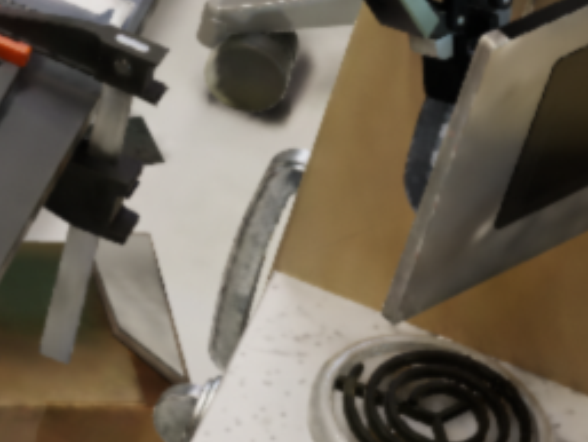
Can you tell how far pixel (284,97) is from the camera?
3.77 m

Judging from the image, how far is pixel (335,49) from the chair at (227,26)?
0.14 m

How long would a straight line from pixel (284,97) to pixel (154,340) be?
0.49 m

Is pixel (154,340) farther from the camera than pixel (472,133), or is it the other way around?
Pixel (154,340)

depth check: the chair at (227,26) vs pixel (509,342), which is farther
The chair at (227,26)

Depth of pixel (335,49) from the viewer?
3.83 m

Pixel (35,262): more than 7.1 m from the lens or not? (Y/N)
N

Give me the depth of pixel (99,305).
3.34 m

